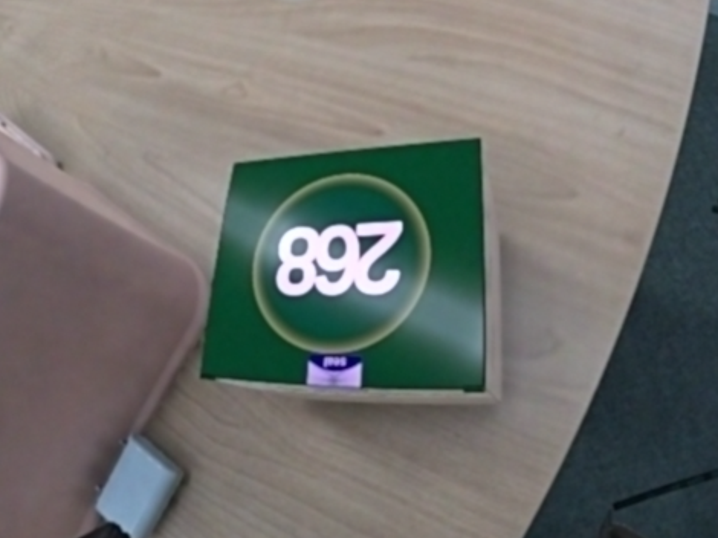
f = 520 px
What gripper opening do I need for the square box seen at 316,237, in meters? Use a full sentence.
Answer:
The square box seen at 316,237 is approximately 0.088 meters in width.
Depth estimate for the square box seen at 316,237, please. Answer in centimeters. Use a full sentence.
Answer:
Measured from the camera, the square box seen at 316,237 is 15.1 centimeters away.
